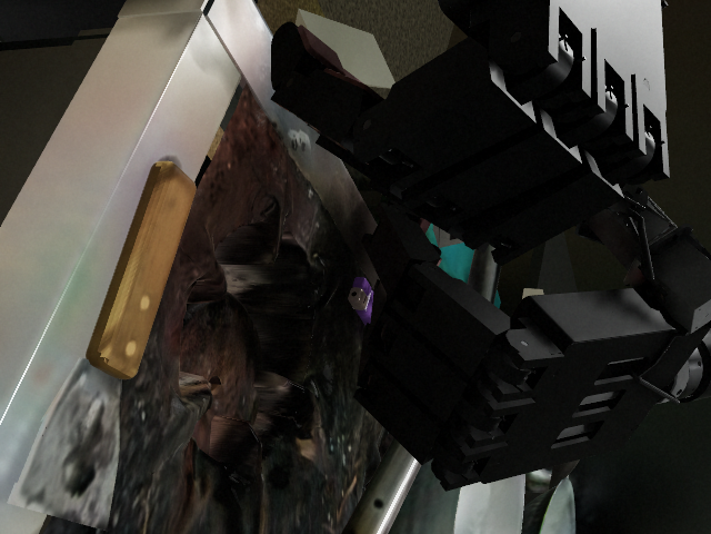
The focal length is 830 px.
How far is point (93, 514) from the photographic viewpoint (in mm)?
402

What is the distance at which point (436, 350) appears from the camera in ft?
1.43

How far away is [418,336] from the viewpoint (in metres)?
0.44

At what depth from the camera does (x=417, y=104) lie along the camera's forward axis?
0.28 meters

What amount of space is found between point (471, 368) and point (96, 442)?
0.615 ft

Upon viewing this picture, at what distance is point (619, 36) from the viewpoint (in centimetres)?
30.5

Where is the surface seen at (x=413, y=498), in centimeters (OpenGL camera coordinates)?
(4.8, -19.3, -69.0)

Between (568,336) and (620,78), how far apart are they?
15.9 cm

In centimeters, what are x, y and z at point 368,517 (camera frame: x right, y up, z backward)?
(0.8, -15.3, -50.7)

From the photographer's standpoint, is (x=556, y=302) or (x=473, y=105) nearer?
(x=473, y=105)

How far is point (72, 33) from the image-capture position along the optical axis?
2.869ft

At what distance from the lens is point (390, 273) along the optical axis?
453 millimetres

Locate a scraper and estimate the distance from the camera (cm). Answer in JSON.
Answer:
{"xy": [71, 456], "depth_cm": 38.8}

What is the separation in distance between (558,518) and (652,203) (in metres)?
0.75

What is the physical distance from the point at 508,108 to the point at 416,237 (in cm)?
19.0

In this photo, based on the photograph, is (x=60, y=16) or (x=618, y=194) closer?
(x=618, y=194)

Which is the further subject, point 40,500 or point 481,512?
point 481,512

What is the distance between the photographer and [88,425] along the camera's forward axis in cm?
39.8
